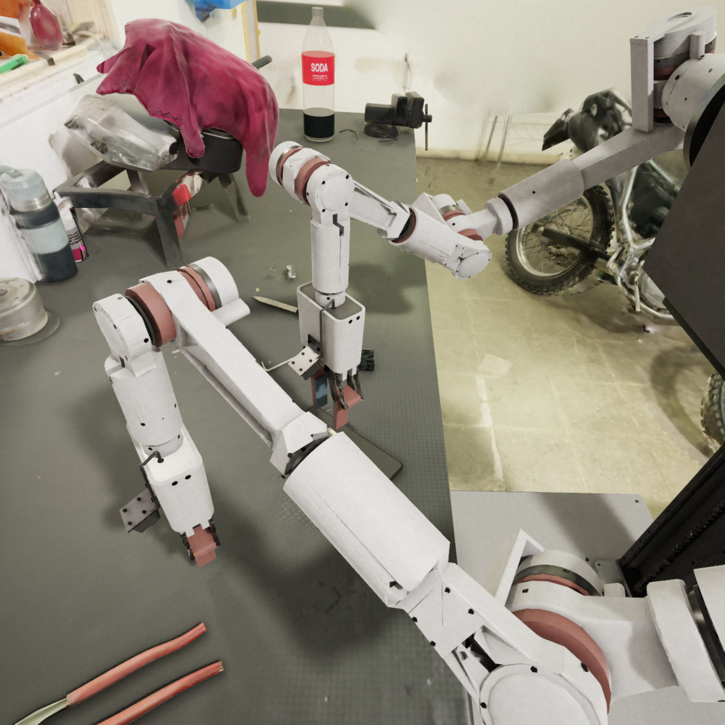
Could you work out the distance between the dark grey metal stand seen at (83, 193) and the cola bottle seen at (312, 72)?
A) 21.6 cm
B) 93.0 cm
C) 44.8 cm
B)
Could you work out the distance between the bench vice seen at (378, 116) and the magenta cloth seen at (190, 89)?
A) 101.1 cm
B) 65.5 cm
A)
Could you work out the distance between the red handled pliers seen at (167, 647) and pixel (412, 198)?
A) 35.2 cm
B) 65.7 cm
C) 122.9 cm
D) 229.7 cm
C)
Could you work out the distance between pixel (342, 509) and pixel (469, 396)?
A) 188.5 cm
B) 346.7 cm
A)
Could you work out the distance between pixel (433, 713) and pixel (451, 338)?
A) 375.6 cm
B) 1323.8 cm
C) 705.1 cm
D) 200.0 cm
D)
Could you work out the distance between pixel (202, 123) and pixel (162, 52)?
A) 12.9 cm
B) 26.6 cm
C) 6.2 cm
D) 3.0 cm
A)
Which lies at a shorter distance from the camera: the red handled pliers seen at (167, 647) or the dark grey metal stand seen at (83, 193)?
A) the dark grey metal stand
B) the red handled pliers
B)
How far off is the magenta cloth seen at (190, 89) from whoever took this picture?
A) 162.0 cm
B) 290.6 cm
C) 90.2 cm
C)
